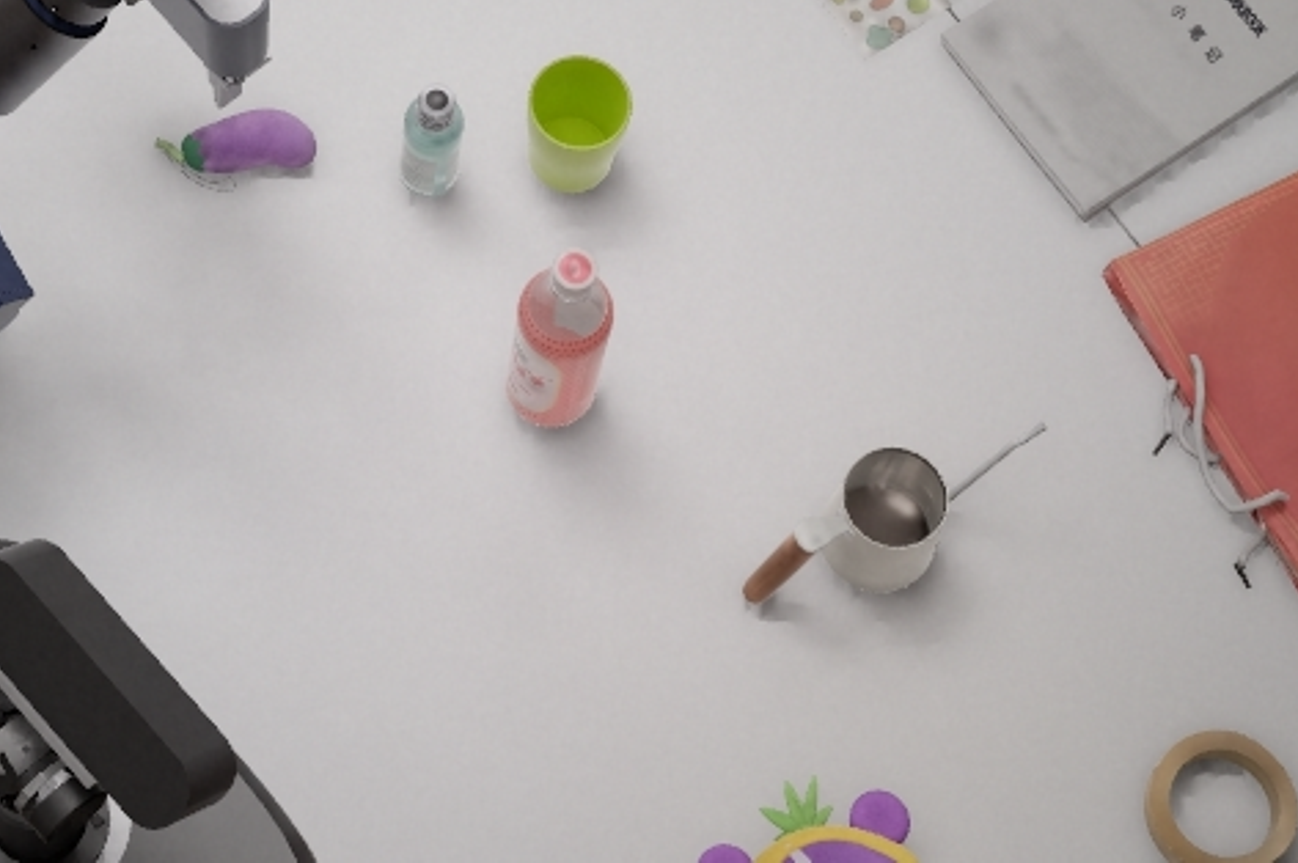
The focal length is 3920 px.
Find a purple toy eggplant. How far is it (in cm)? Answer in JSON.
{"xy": [226, 149], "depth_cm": 271.8}
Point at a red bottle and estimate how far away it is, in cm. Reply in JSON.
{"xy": [545, 322], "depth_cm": 254.7}
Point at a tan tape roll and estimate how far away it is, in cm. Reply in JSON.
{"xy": [1274, 770], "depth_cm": 262.9}
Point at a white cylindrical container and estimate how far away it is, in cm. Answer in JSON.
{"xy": [895, 485], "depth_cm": 269.6}
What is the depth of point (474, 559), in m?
2.66
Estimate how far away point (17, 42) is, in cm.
241.1
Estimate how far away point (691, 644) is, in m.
2.65
